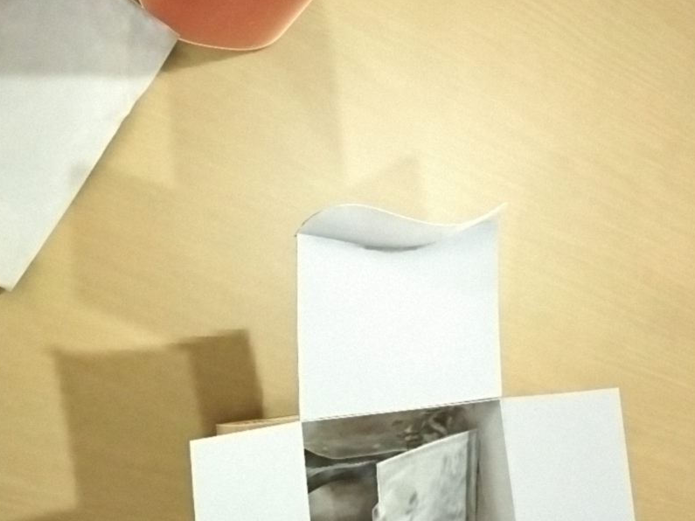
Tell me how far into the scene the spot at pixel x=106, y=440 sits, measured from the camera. 14.6 in
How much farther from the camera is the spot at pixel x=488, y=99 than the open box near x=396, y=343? 6.5 in
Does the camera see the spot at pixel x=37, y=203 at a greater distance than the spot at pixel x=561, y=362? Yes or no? No
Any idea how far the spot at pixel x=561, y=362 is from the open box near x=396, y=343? 7.4 in
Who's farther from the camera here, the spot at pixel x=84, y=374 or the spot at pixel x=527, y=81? The spot at pixel x=527, y=81
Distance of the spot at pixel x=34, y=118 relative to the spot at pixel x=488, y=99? 9.1 in
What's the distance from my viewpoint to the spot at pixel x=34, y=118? 14.7 in
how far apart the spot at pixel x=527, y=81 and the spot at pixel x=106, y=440 11.3 in
